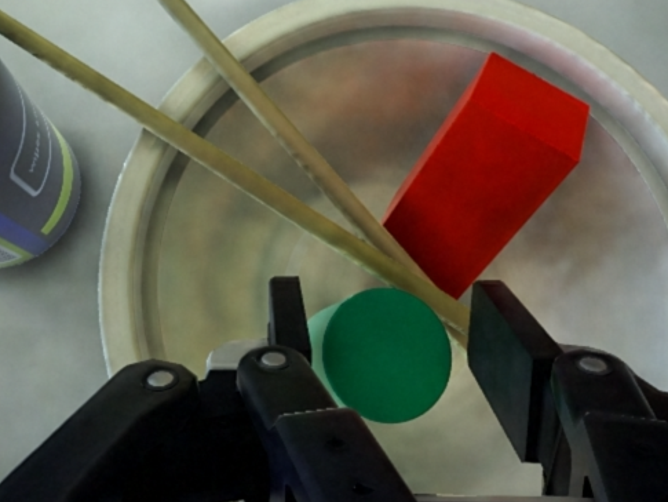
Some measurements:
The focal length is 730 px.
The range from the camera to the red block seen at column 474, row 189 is 192 millimetres.
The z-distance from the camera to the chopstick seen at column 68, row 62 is 159 millimetres.
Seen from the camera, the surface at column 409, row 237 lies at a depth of 209 millimetres.
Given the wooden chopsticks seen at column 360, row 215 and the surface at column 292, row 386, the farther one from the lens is the wooden chopsticks seen at column 360, row 215.
